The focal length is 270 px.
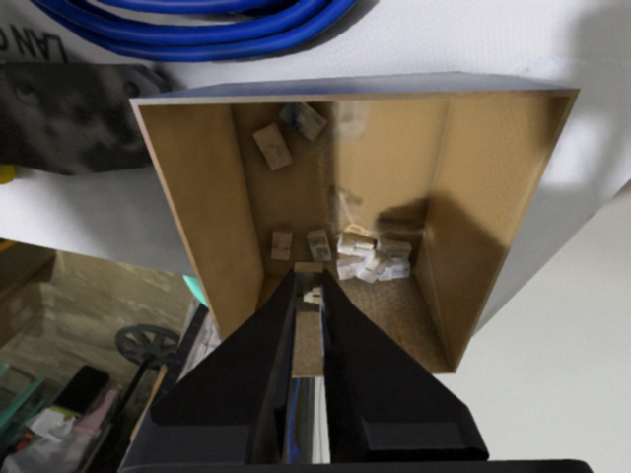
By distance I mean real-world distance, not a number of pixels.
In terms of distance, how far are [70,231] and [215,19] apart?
17.2 cm

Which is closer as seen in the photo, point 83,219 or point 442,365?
point 442,365

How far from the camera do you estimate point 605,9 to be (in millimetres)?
113

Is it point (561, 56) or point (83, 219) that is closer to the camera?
point (561, 56)

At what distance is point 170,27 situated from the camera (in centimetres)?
11.6

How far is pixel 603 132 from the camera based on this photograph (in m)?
0.140

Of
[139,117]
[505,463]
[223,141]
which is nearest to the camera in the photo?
[505,463]

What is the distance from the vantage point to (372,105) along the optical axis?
0.137m

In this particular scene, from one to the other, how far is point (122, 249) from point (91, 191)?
46mm

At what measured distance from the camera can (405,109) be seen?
0.449 ft

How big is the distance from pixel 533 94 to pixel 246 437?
0.095 metres

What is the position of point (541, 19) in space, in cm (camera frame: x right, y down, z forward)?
(9.8, -9.4, 11.6)

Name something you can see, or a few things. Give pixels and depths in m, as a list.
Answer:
- small rectangular block (400,254): 0.176 m

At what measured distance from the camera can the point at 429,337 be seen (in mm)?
152

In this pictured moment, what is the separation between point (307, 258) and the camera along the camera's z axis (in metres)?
0.193

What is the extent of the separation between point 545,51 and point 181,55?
0.163 m

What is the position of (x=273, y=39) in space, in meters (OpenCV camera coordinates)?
(-0.018, -0.083, 0.114)

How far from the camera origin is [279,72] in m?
0.132
